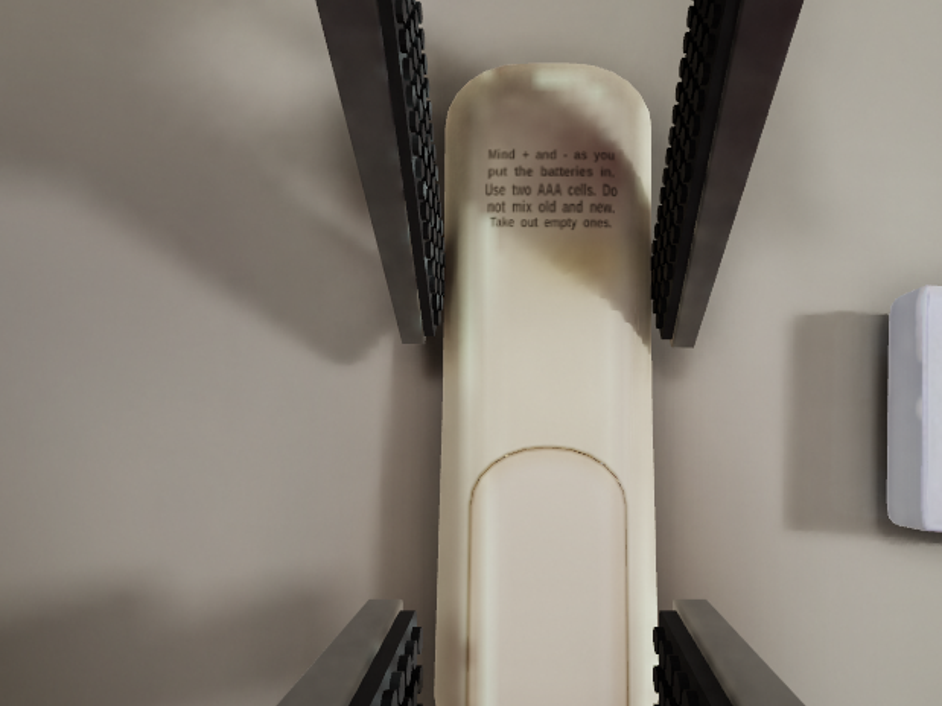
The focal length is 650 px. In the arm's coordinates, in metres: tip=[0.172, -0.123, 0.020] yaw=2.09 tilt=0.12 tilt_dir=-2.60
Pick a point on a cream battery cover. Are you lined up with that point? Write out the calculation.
Cream battery cover: at (524, 645)
Going straight down, the gripper lands at: (536, 613)
Offset right in the image ≈ -0.002 m
Offset up in the image ≈ -0.006 m
Image right, in the arm's axes = (cos(yaw), sin(yaw)) = (cos(2.09), sin(2.09)) = (-0.496, 0.868)
Image up, in the arm's axes = (-sin(yaw), cos(yaw)) = (-0.868, -0.496)
Move = offset right * image right + offset up * image up = -0.002 * (-0.496, 0.868) + (-0.006) * (-0.868, -0.496) = (0.006, 0.001) m
Goal = tip + move = (0.172, -0.123) + (0.006, 0.001) = (0.178, -0.122) m
Length of the move = sqrt(0.006^2 + 0.001^2) = 0.006 m
Lined up (within 0.02 m)? 0.006 < 0.02, so yes
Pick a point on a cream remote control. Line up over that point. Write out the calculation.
Cream remote control: at (516, 204)
Going straight down, the gripper lands at: (536, 613)
Offset right in the image ≈ -0.004 m
Offset up in the image ≈ 0.080 m
Image right, in the arm's axes = (cos(yaw), sin(yaw)) = (cos(2.09), sin(2.09)) = (-0.496, 0.868)
Image up, in the arm's axes = (-sin(yaw), cos(yaw)) = (-0.868, -0.496)
Move = offset right * image right + offset up * image up = -0.004 * (-0.496, 0.868) + 0.080 * (-0.868, -0.496) = (-0.067, -0.043) m
Goal = tip + move = (0.172, -0.123) + (-0.067, -0.043) = (0.105, -0.166) m
Length of the move = sqrt((-0.067)^2 + (-0.043)^2) = 0.080 m
Lined up before the move (within 0.02 m)? 0.080 >= 0.02, so no
